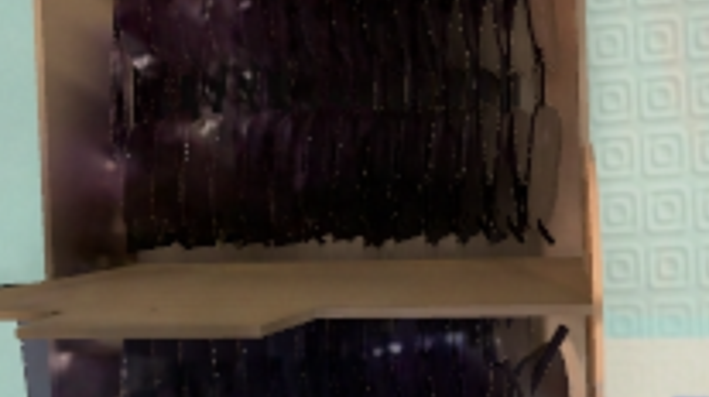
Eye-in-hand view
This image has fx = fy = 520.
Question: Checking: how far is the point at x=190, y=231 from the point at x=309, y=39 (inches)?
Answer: Roughly 3.8 in.

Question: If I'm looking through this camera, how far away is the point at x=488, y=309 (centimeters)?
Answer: That's 14.5 cm.

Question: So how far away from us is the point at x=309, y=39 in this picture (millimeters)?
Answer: Close to 231 mm.

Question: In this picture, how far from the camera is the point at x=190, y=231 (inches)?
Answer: The camera is 10.2 in from the point at x=190, y=231.

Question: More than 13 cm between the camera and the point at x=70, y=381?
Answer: yep

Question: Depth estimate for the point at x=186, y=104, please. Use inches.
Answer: Roughly 10.5 in from the viewpoint.

